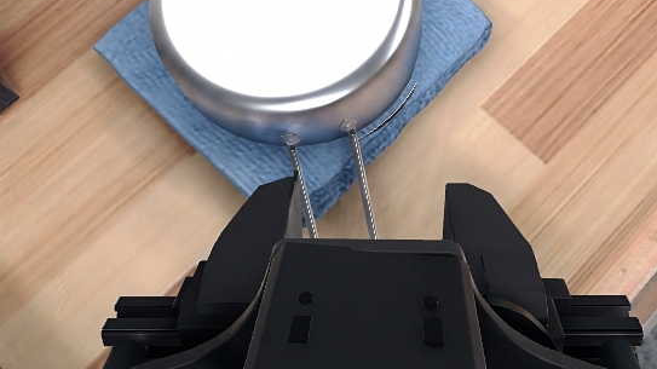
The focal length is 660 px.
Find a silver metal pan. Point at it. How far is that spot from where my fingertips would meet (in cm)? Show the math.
Where the fingertips would meet: at (375, 216), depth ~ 16.8 cm
Silver metal pan: at (281, 24), depth ~ 21.1 cm
Ahead = object depth - fingertip depth = 21.1 - 16.8 = 4.3 cm
Right of the fingertips ~ -3.1 cm
Down from the fingertips ~ -5.5 cm
Distance = sqrt(ahead**2 + right**2 + down**2) = sqrt(4.3**2 + (-3.1)**2 + (-5.5)**2) = 7.6 cm
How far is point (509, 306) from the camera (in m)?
0.110
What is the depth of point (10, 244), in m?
0.230
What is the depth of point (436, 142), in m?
0.234
